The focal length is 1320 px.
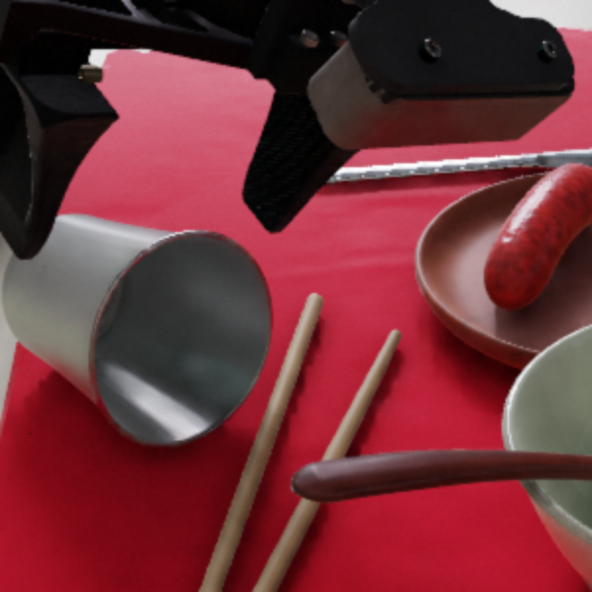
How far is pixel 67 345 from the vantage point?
44.7cm

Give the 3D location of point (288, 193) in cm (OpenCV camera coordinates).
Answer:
(-0.3, -3.6, 46.8)

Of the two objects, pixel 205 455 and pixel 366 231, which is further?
pixel 366 231

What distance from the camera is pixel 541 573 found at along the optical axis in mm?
403

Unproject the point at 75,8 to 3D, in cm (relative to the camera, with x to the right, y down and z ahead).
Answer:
(-5.8, -7.5, 35.3)

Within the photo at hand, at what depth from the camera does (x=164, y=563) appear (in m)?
0.416

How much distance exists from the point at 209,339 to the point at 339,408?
0.056m

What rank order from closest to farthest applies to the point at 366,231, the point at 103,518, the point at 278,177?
the point at 103,518, the point at 278,177, the point at 366,231

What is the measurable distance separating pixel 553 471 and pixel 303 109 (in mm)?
164

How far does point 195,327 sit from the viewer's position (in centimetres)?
50.0

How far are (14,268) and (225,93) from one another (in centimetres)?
26.9

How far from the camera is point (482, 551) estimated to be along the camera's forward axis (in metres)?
0.412

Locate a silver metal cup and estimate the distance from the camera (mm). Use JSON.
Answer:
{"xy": [211, 315], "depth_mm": 495}

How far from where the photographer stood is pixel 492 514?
1.399 feet

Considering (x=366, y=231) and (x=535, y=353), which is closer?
(x=535, y=353)

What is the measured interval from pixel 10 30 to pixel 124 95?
15.13 inches

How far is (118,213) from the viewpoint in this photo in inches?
24.37

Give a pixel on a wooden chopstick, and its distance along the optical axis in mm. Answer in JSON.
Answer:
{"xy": [297, 345], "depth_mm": 504}

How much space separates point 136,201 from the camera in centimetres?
62.7

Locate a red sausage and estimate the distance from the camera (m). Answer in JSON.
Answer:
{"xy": [539, 225], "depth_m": 0.513}
